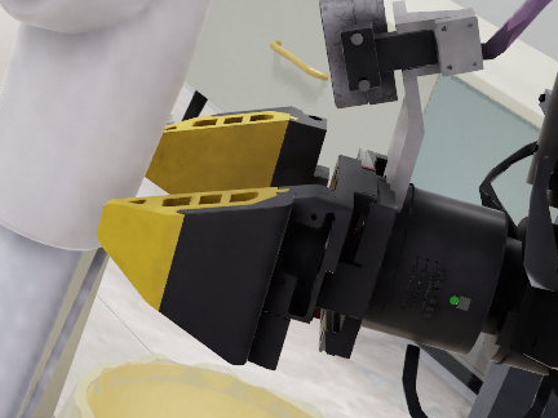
**Question:** Compared with the point at (283,112), is the white pedestal fan at pixel (63,67) closer to the camera? Write 1 for yes and 0 for no.
**Answer:** 1

**Question:** Which has more distance from the camera: the point at (134,388) or the point at (115,62)?
**Answer:** The point at (134,388)

**Question:** Is the point at (31,50) nearer than 100 cm to the camera or not? Write 1 for yes and 0 for no.
**Answer:** 1

**Question:** How far is the point at (283,112) to the point at (31,50)? I need it in centimeters.
**Answer:** 13 cm

**Question:** dist the point at (134,388) to the white pedestal fan at pixel (63,67)? I need it in centimeters.
**Answer:** 81 cm

